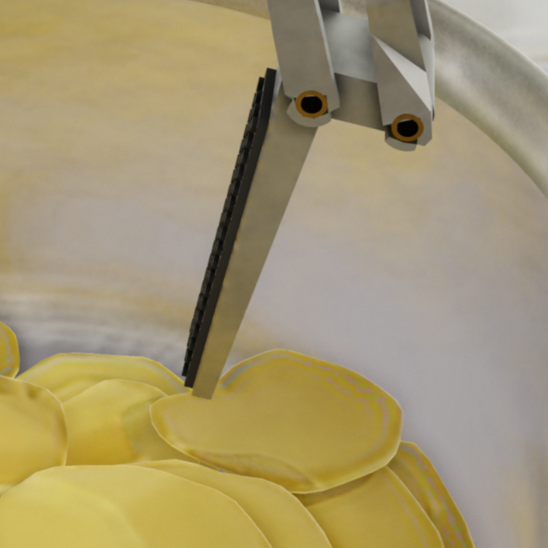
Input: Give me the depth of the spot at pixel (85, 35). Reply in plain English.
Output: The spot at pixel (85, 35) sits 430 mm from the camera.
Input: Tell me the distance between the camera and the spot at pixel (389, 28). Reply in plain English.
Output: In this image, the depth of the spot at pixel (389, 28) is roughly 287 mm.
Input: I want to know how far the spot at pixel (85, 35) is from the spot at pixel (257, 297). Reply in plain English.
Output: The direct distance between the spot at pixel (85, 35) and the spot at pixel (257, 297) works out to 92 mm.
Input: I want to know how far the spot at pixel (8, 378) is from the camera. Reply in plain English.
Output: The distance from the camera to the spot at pixel (8, 378) is 379 mm.
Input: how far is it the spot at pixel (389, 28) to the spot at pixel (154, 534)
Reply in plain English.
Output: The actual distance between the spot at pixel (389, 28) and the spot at pixel (154, 534) is close to 124 mm.
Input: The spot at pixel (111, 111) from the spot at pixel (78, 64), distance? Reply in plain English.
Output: Measured point to point, the spot at pixel (111, 111) and the spot at pixel (78, 64) are 17 mm apart.
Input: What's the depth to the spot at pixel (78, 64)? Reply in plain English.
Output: Looking through the camera, the spot at pixel (78, 64) is about 436 mm away.
